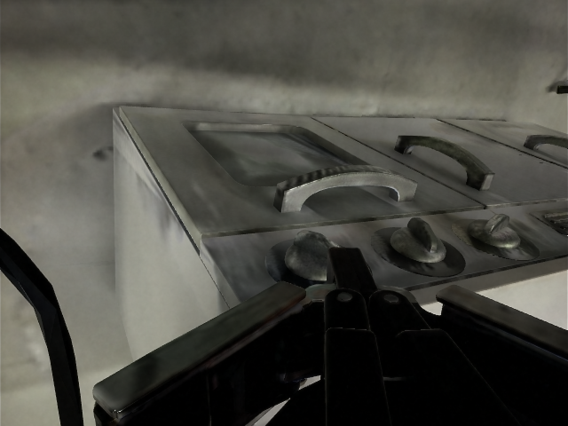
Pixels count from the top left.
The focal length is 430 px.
Can you tell me which is farther away, the spot at column 303, row 79 or the toy oven knob at column 415, row 244? Format: JSON

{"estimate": "spot at column 303, row 79"}

How far is the spot at column 437, row 361 from where the picture was taken in cm? Format: JSON

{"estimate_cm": 9.3}

which one is more distant the spot at column 446, row 339 or the spot at column 37, row 238
Format: JSON

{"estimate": "spot at column 37, row 238"}

10 cm — is the spot at column 555, row 277 closer than that to the camera? Format: JSON

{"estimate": false}

Let me know the depth of the spot at column 290, row 409. Use cm. Format: JSON

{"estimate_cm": 8.8}

How far is the spot at column 203, row 263 from where the picture was taken in cm? Format: JSON

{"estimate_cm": 25.0}

How distant is the toy oven knob at column 415, row 244 from the spot at column 437, row 361 in cm? Format: JSON

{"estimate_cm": 17.9}

